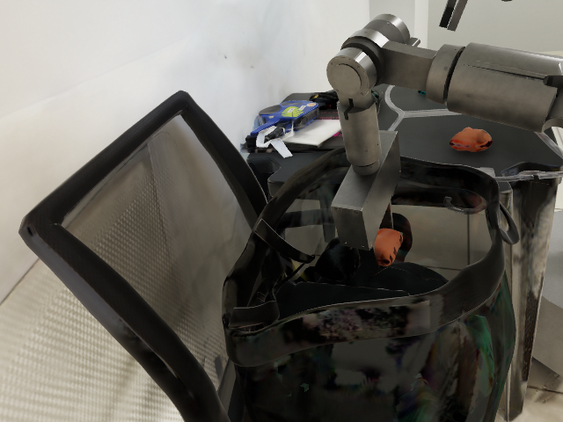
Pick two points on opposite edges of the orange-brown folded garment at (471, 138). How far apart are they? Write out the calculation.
Real span ≈ 4.8 cm
Opposite edges: (470, 151), (472, 129)
Span in the image = √((472 - 470)² + (151 - 129)²) = 22 px
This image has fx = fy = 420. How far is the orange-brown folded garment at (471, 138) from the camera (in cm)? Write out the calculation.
Distance = focal length × real span / span in the image = 420 × 4.8 / 22 = 91.6 cm
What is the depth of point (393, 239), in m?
0.688
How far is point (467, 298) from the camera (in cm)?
43.6
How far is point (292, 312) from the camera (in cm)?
67.9
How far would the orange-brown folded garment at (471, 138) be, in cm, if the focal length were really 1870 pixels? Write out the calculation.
Distance = focal length × real span / span in the image = 1870 × 4.8 / 22 = 408.0 cm
